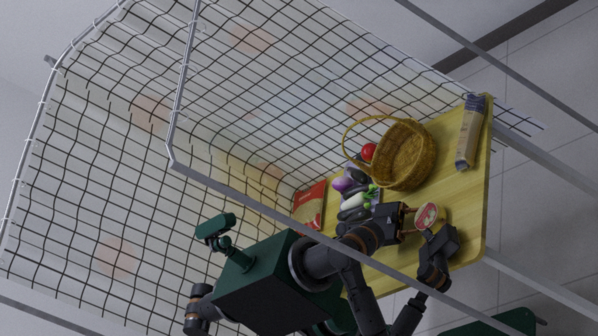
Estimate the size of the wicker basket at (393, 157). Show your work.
Physical size ≈ 29.4 cm
Opposite edges: (360, 119), (424, 179)
Apparent size = sqrt((424 - 360)^2 + (179 - 119)^2) = 88 px
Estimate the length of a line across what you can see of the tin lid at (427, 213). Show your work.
Physical size ≈ 9.9 cm
Opposite edges: (418, 229), (435, 203)
Apparent size = sqrt((435 - 418)^2 + (229 - 203)^2) = 31 px
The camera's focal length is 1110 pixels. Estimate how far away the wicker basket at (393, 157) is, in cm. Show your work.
Depth = focal length * physical size / apparent size = 1110 * 29.4 / 88 = 370.8 cm
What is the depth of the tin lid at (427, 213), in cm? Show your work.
Depth = focal length * physical size / apparent size = 1110 * 9.9 / 31 = 354.5 cm
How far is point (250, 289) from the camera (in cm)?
325.3
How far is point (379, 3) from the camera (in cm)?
479.0
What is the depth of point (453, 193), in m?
3.486
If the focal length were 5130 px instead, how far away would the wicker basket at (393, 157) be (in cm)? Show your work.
Depth = focal length * physical size / apparent size = 5130 * 29.4 / 88 = 1713.9 cm
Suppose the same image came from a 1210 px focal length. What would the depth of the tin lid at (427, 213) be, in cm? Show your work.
Depth = focal length * physical size / apparent size = 1210 * 9.9 / 31 = 386.4 cm
